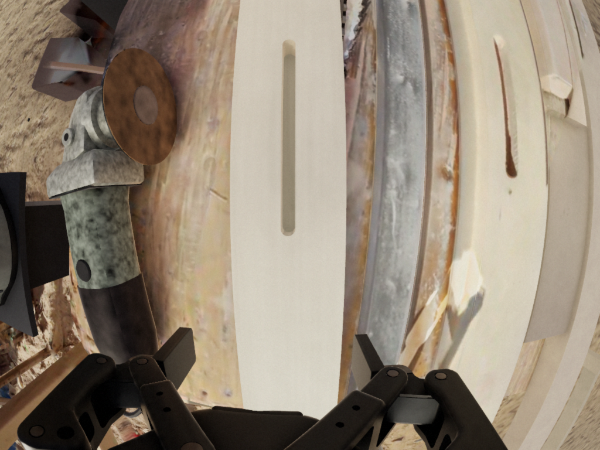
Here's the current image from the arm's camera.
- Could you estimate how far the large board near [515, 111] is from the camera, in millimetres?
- 196 millimetres
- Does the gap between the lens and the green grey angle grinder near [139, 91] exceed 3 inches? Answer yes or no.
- yes
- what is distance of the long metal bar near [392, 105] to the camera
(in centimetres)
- 23.6 centimetres
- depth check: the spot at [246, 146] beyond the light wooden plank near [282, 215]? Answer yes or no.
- no
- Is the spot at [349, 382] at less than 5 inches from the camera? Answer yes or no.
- no
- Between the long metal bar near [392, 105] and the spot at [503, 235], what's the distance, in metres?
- 0.153 metres
